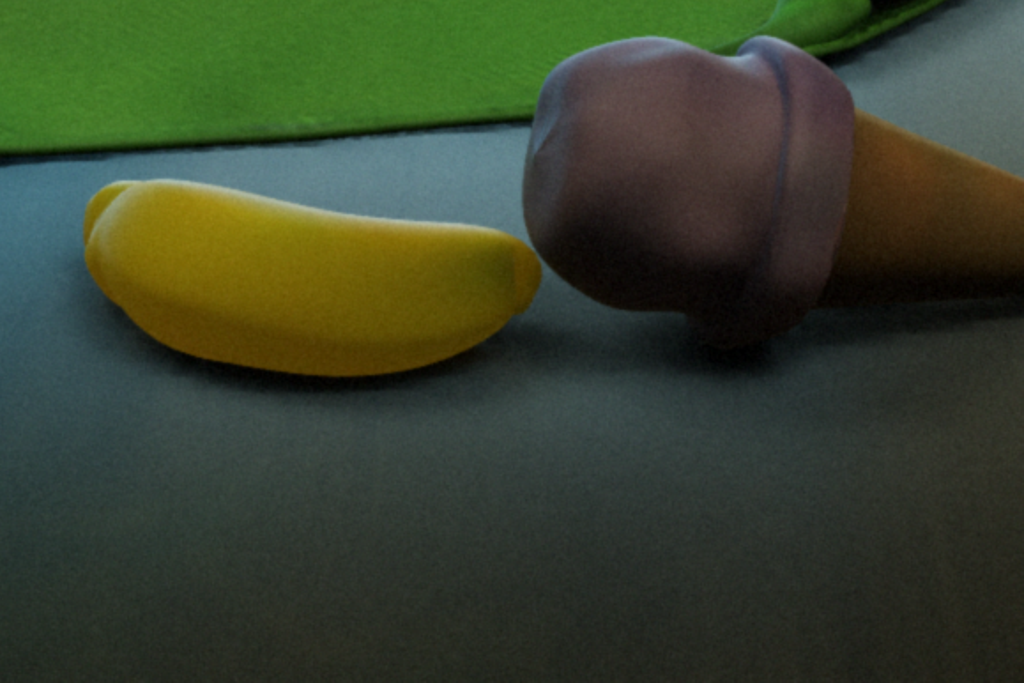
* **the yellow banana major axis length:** 6 cm.
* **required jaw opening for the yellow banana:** 2 cm.
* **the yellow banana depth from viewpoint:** 41 cm.
